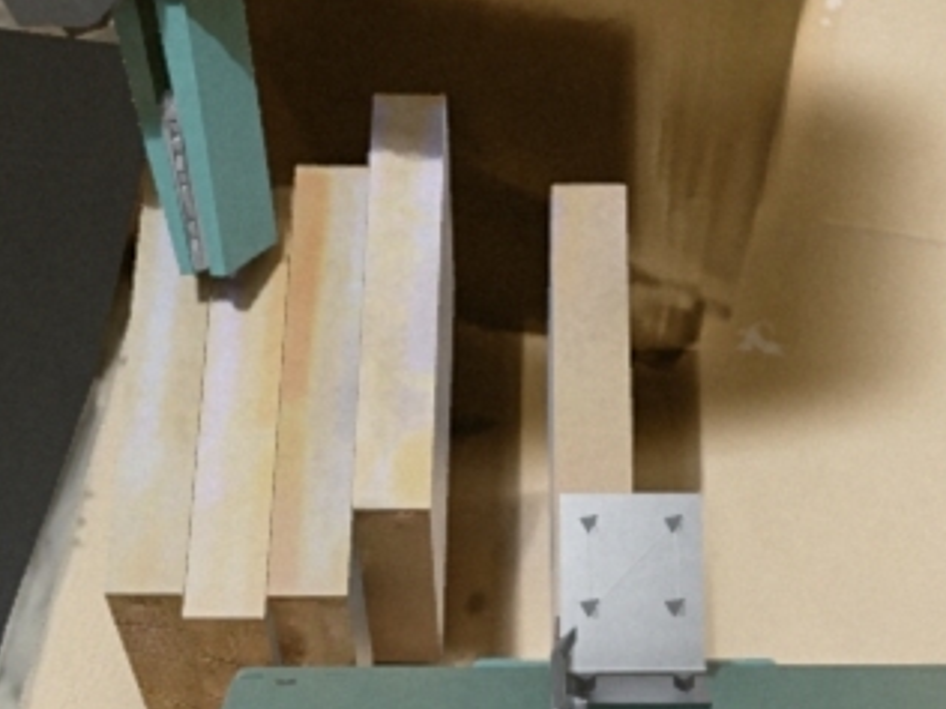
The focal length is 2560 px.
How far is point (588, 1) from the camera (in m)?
0.826
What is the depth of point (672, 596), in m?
0.481
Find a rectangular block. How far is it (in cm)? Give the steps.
Position in the image: (582, 294)
Edge pixels: (547, 417), (630, 417)
Apparent span = 630 - 547 = 83 px
Physical span: about 2.1 cm
Depth = focal length * physical span / apparent span = 2560 * 2.1 / 83 = 64.8 cm
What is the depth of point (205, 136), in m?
0.614
